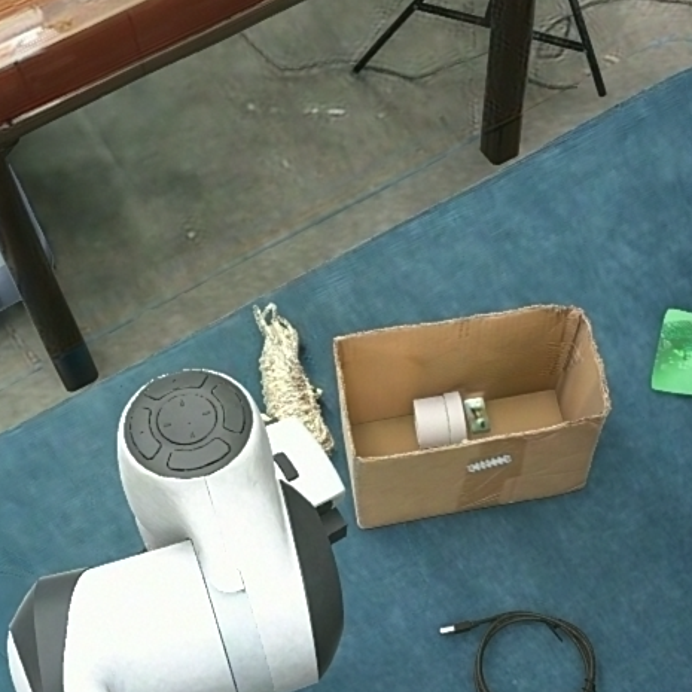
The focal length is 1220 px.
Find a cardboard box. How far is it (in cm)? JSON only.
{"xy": [534, 359], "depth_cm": 121.8}
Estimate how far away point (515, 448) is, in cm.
111.1
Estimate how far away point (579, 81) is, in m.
2.454
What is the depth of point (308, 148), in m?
2.450
